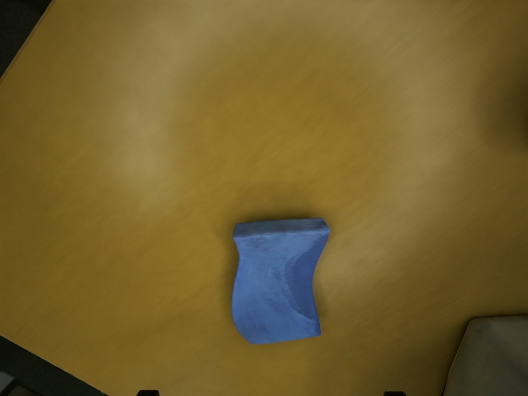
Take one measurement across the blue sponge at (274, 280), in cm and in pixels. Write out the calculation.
True size: about 5.8 cm
Opposite edges: (234, 280), (312, 281)
Size in the image = sqrt((312 - 234)^2 + (281 - 280)^2) = 78 px
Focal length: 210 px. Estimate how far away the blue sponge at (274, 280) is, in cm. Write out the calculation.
Depth = focal length * true size / size in the image = 210 * 5.8 / 78 = 15.6 cm
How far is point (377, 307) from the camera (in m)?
0.18
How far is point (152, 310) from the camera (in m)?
0.18
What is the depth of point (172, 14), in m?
0.12
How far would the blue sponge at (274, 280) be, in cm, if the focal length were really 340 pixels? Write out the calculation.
Depth = focal length * true size / size in the image = 340 * 5.8 / 78 = 25.3 cm
